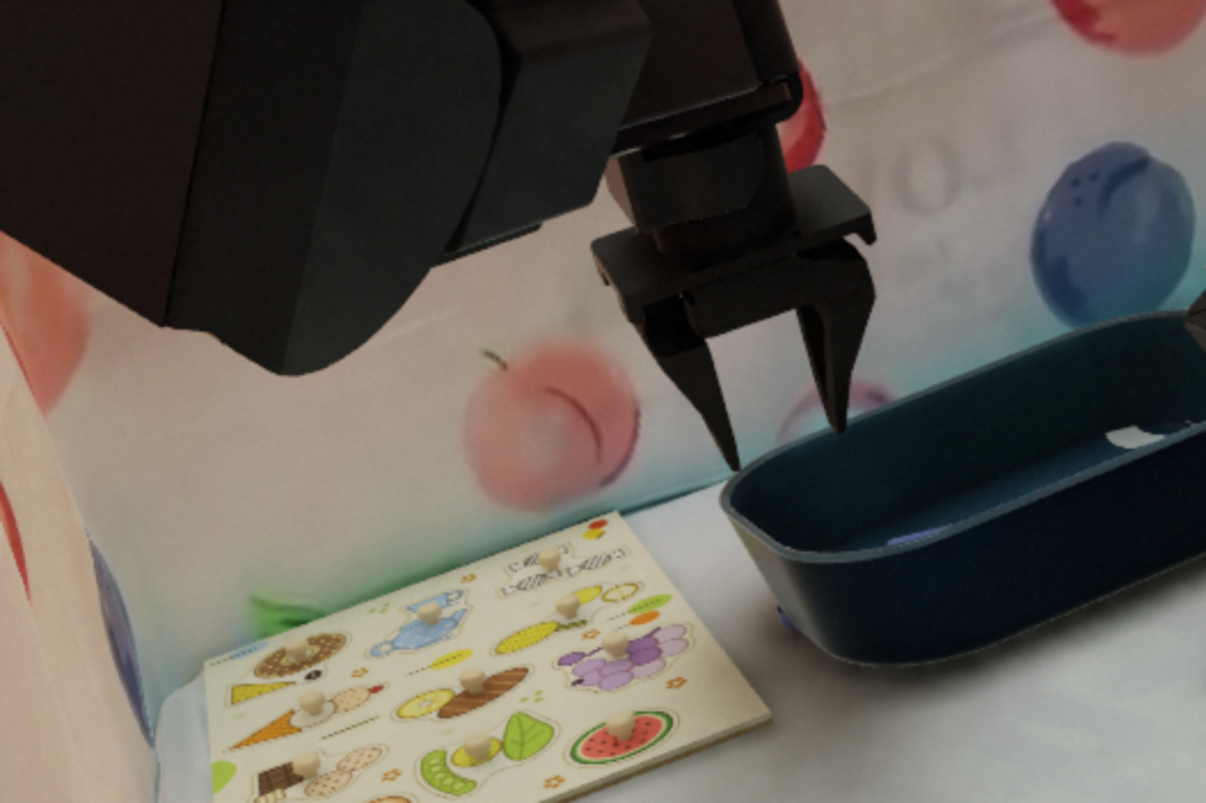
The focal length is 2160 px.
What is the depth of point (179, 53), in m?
0.473
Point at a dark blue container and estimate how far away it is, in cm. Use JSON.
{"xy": [1042, 479], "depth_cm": 98.6}
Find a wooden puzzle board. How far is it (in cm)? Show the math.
Position in the image: (726, 712)
Edges: (212, 799), (693, 613)
Span in pixels = √((693 − 212)² + (799 − 613)²) = 516 px
Physical span ≈ 22.0 cm
Depth = focal length × physical span / span in pixels = 2160 × 22.0 / 516 = 92.1 cm
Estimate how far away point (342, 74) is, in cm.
47.9
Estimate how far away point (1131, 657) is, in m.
0.808
